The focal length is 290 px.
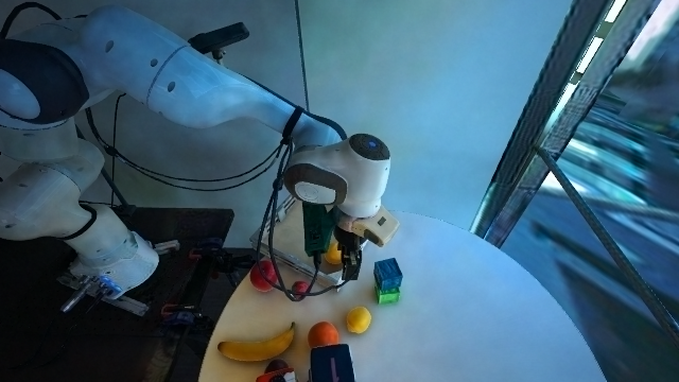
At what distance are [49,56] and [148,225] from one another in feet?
2.636

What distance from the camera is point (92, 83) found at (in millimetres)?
400

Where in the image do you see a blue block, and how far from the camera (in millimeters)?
(392, 273), 724 millimeters

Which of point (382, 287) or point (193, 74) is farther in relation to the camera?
point (382, 287)

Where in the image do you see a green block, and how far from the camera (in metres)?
(383, 298), 0.762 metres

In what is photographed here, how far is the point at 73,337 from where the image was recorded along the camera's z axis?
764 mm

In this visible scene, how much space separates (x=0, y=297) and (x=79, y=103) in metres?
0.887

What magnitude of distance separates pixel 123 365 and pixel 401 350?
676 mm

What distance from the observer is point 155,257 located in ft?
2.815

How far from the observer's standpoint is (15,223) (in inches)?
20.53

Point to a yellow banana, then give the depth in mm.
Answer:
(273, 344), 679 mm

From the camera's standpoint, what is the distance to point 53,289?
33.54 inches

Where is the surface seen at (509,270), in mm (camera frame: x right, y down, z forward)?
(489, 227, 842)

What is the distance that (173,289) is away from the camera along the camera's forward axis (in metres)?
0.844

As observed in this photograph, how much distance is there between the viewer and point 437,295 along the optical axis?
2.601 feet

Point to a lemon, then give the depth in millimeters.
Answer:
(355, 324), 698 millimeters

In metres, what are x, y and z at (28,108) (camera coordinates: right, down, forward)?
(-0.390, -0.103, 0.367)

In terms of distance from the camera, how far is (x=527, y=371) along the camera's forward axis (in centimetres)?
66.3

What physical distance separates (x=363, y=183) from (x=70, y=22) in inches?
18.80

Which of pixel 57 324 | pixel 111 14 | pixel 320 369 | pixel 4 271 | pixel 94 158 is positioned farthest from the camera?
pixel 4 271

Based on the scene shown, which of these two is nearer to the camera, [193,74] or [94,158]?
[193,74]
